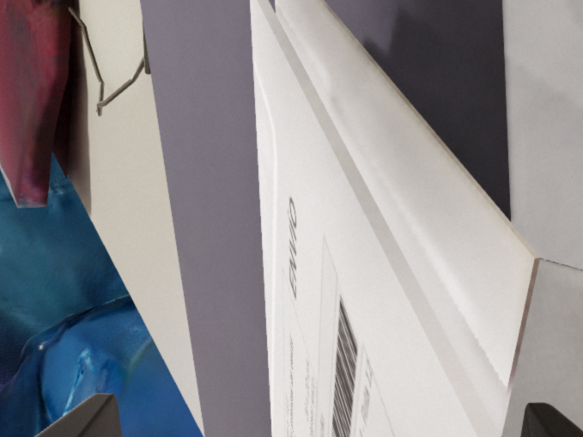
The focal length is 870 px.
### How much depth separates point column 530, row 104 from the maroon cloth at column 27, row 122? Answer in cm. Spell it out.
thirty-seven centimetres

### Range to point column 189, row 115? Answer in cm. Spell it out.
twenty-eight centimetres

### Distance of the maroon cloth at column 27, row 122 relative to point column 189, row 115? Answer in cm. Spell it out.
twenty-eight centimetres

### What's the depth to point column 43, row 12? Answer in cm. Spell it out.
fifty centimetres

